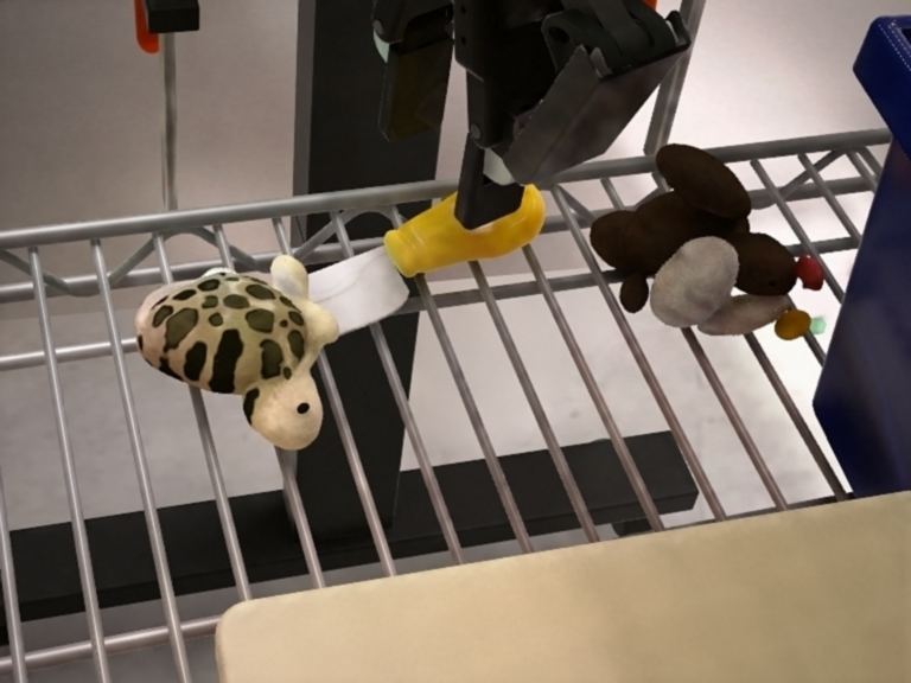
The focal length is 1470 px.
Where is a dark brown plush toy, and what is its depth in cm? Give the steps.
Position in the image: (714, 210)
Edges: (640, 205), (789, 340)
Apparent span = √((789 − 640)² + (340 − 205)²) = 201 px
Physical span ≈ 6.6 cm
Depth = focal length × physical span ÷ apparent span = 1470 × 6.6 ÷ 201 = 48.3 cm
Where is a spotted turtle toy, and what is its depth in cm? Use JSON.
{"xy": [287, 337], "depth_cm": 42.1}
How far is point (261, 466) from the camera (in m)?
1.334
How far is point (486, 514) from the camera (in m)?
1.204
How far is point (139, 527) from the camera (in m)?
1.159
